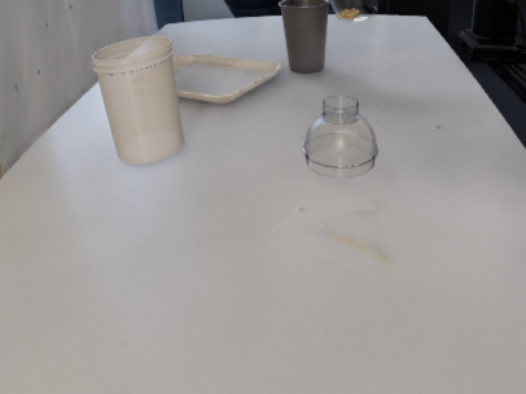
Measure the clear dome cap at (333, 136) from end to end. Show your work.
Actual size: about 7.8 cm
Edge pixels: (305, 136), (375, 136)
Apparent size = 375 - 305 = 70 px
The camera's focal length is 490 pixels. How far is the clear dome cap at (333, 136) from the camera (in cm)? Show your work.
Distance from the camera = focal length * actual size / apparent size = 490 * 7.8 / 70 = 54.6 cm
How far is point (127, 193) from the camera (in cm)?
53.2
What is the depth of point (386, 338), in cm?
36.0
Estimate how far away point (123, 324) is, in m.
0.377
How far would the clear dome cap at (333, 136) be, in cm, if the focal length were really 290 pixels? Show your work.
Distance from the camera = focal length * actual size / apparent size = 290 * 7.8 / 70 = 32.3 cm
